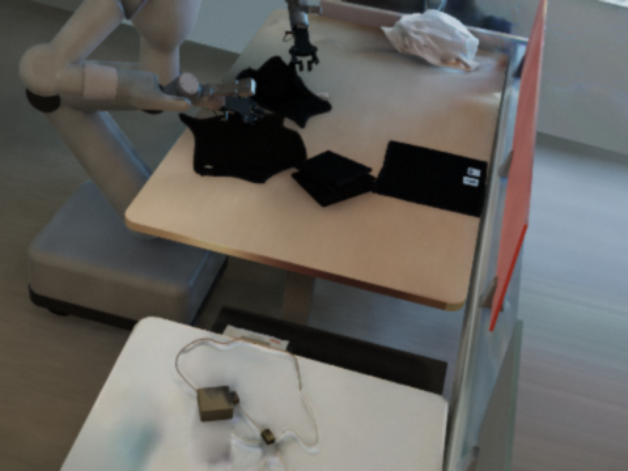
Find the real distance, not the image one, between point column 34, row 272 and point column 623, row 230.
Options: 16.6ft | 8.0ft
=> 8.0ft
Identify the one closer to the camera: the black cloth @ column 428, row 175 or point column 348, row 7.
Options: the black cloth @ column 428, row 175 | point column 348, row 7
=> the black cloth @ column 428, row 175
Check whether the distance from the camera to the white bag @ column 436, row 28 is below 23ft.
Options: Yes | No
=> Yes
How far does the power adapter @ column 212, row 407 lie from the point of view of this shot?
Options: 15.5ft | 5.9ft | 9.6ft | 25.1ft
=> 5.9ft
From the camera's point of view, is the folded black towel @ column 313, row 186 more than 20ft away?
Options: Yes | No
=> No
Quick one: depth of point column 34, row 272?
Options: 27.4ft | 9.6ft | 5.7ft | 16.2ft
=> 9.6ft
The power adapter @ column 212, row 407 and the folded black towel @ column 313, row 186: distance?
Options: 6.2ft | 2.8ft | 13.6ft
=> 2.8ft
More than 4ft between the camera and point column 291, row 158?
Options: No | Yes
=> Yes
